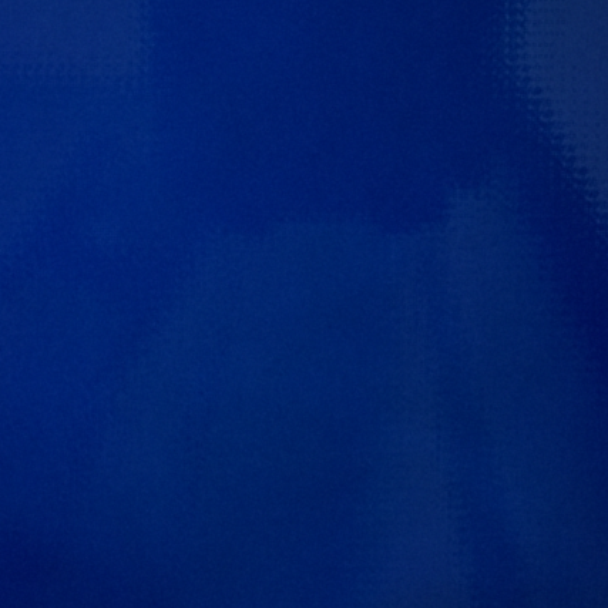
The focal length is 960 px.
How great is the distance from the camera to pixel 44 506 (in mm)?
171

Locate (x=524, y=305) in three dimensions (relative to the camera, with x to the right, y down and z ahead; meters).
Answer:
(0.035, 0.000, 0.151)

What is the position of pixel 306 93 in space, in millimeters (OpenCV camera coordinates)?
(0, -30, 135)

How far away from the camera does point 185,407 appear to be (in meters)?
0.161

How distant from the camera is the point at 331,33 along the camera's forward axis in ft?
0.430

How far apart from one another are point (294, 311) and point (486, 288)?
0.100 feet

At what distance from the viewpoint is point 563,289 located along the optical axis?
14.9 cm

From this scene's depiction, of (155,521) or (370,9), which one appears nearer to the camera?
(370,9)

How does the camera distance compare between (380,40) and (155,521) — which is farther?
(155,521)

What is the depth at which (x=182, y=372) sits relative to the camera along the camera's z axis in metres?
0.158

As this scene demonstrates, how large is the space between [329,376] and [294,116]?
0.145ft

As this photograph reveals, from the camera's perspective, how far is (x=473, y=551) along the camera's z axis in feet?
0.575

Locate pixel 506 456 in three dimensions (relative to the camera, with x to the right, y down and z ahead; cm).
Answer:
(3.5, 2.6, 16.5)

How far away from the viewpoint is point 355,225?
145 mm

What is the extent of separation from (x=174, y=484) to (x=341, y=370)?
0.121ft

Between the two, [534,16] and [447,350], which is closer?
[534,16]

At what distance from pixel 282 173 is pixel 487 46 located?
3.4 cm

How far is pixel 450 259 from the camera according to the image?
0.147 meters

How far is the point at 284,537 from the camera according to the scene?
0.174 metres

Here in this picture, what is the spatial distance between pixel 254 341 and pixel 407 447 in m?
0.033

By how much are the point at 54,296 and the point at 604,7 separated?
0.091 meters
